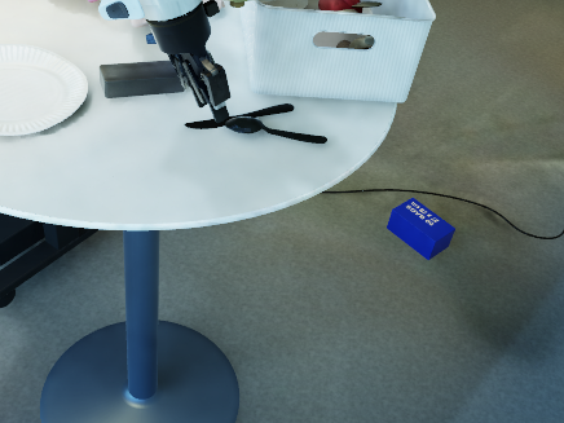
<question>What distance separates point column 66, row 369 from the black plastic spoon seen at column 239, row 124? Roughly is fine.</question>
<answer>approx. 4 ft</answer>
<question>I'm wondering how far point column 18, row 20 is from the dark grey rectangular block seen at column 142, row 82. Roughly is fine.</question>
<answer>approx. 1 ft</answer>
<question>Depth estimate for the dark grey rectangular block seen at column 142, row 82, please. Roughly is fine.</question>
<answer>approx. 4 ft</answer>
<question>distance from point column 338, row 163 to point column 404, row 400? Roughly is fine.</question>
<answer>approx. 4 ft</answer>
